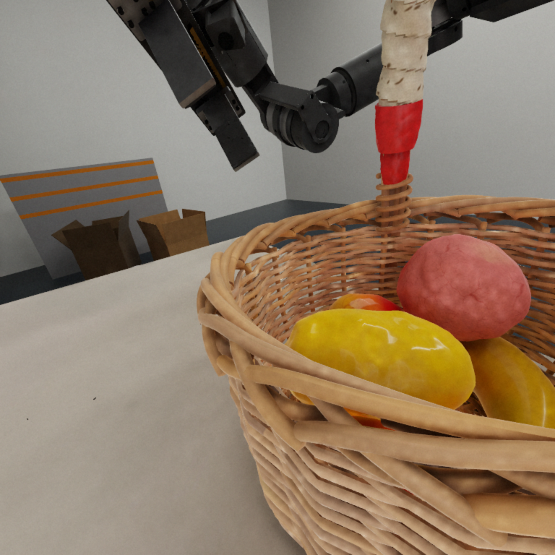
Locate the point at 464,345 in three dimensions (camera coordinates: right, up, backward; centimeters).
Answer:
(11.4, -4.1, -16.5)

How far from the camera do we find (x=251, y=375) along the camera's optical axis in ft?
0.207

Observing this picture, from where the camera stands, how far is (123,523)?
0.134 metres

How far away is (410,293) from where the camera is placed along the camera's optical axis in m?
0.156

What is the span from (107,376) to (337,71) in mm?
521

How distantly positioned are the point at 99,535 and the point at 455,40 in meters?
0.711

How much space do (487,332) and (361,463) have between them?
0.126m

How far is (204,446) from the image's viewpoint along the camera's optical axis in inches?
6.49

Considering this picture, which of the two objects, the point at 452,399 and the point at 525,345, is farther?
the point at 525,345

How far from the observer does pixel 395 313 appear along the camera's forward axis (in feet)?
0.383

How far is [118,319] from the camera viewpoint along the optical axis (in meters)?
0.314

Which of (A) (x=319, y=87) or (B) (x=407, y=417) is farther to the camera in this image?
(A) (x=319, y=87)

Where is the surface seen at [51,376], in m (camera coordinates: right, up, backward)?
(-0.199, -0.087, -0.238)

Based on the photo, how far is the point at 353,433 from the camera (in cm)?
4.8

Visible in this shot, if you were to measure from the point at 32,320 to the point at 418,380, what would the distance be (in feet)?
1.403

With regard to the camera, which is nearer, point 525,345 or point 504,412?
point 504,412

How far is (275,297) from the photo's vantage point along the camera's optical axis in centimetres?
18.2
